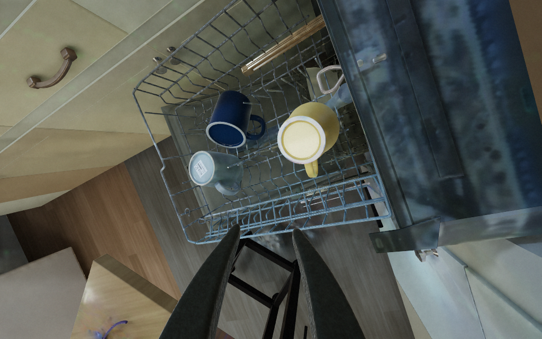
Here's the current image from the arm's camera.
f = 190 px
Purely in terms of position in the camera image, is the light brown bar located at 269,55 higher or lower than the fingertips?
The light brown bar located at 269,55 is higher in the camera image.
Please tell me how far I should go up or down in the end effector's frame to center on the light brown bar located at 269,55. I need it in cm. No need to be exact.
The TCP, moving up or down in the gripper frame to center on the light brown bar located at 269,55, needs to go 19 cm up.
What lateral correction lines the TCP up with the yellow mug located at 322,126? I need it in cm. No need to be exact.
For the yellow mug located at 322,126: 8 cm to the right.
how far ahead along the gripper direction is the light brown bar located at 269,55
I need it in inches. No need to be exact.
13 in along the approach axis.
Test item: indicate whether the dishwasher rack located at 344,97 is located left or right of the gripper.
Hmm, right.
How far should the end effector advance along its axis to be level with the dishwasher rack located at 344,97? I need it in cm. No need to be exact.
23 cm in the pointing direction.
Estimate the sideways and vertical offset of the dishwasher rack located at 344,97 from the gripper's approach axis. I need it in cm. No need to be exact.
Aligning the claw with the dishwasher rack located at 344,97 in the gripper's frame takes 13 cm to the right and 10 cm up.
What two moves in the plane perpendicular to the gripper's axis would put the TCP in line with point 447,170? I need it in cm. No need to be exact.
In the gripper's own frame, pointing the fingers straight at point 447,170 calls for a shift of 15 cm to the right and 4 cm up.
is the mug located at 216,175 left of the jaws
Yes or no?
Yes.
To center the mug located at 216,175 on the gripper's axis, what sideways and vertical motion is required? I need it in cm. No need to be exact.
Aligning the claw with the mug located at 216,175 in the gripper frame takes 11 cm to the left and 5 cm down.
